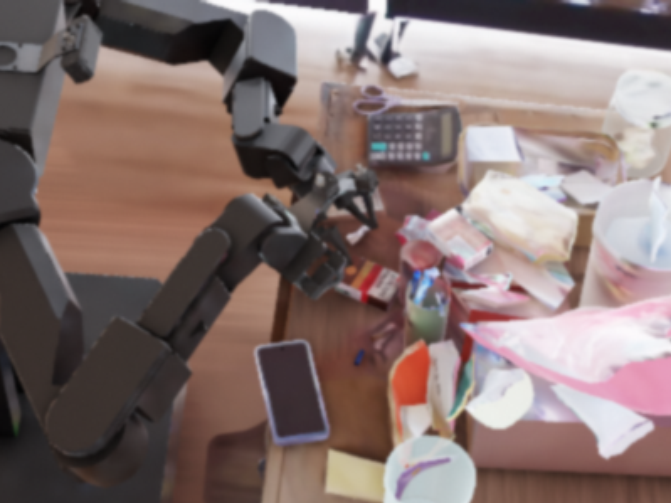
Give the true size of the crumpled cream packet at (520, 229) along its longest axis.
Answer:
17 centimeters
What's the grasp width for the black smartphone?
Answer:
8 centimeters
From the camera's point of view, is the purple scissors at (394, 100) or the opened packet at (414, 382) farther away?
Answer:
the purple scissors
